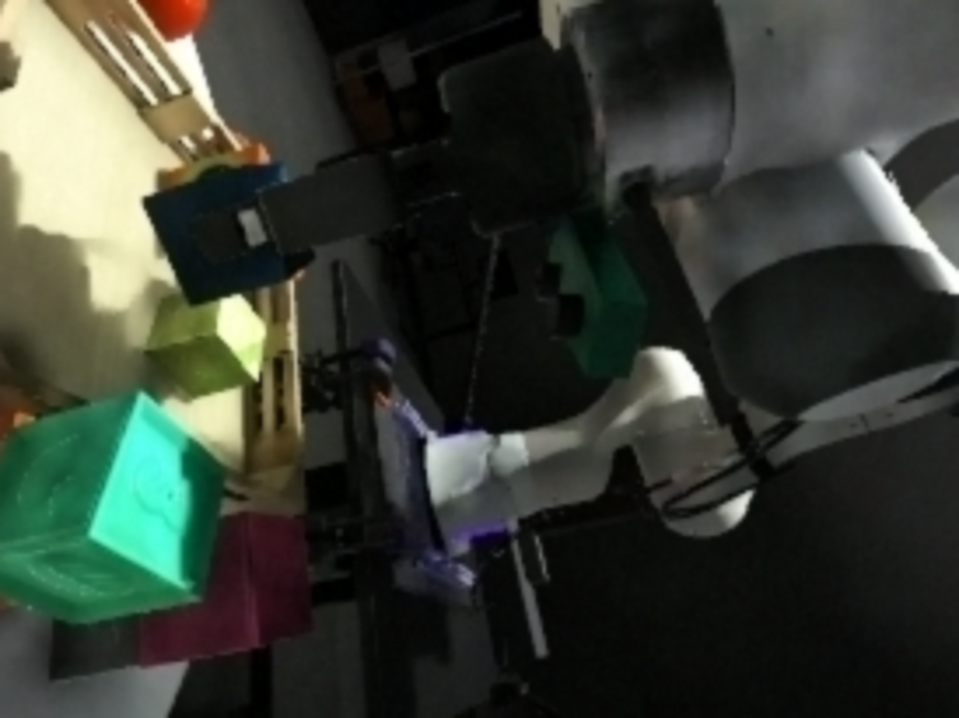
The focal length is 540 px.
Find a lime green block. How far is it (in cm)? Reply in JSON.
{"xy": [204, 337], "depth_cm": 34.0}
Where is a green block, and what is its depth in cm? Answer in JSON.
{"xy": [113, 467], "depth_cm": 16.3}
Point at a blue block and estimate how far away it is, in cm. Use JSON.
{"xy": [229, 183], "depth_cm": 24.3}
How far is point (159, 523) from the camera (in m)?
0.180
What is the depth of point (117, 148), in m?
0.375
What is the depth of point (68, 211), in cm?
31.4
